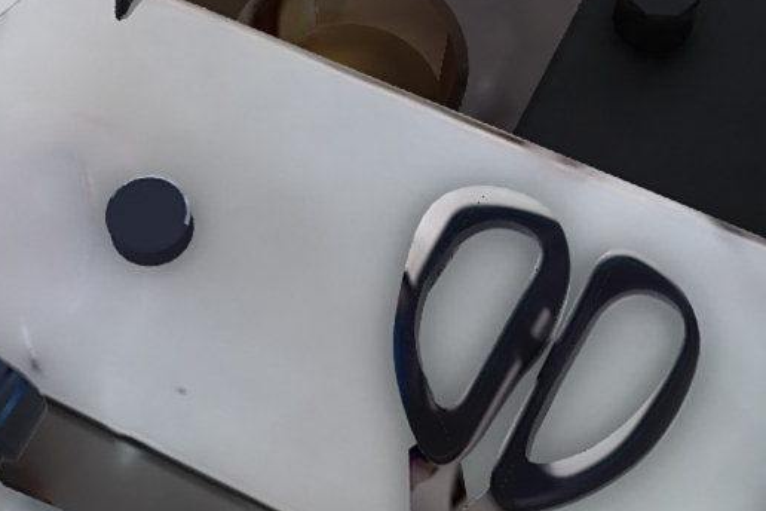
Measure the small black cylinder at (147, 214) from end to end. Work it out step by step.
Real size ≈ 2.7 cm
Opposite edges: (135, 178), (164, 264)
Apparent size = √((164 - 135)² + (264 - 178)²) = 91 px
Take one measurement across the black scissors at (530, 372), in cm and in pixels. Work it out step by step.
Real size ≈ 8.5 cm
Opposite edges: (394, 372), (696, 372)
Apparent size = 696 - 394 = 302 px
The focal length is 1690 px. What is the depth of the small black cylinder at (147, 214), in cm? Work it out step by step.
Distance from the camera = focal length × real size / apparent size = 1690 × 2.7 / 91 = 50.1 cm
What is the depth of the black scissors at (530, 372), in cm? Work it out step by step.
Distance from the camera = focal length × real size / apparent size = 1690 × 8.5 / 302 = 47.6 cm
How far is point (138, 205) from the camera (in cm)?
50.7
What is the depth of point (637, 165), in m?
1.085
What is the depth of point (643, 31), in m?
1.100
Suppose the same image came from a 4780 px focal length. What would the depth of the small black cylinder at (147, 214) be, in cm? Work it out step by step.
Distance from the camera = focal length × real size / apparent size = 4780 × 2.7 / 91 = 141.8 cm
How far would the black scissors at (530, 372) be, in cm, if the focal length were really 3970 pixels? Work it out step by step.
Distance from the camera = focal length × real size / apparent size = 3970 × 8.5 / 302 = 111.7 cm
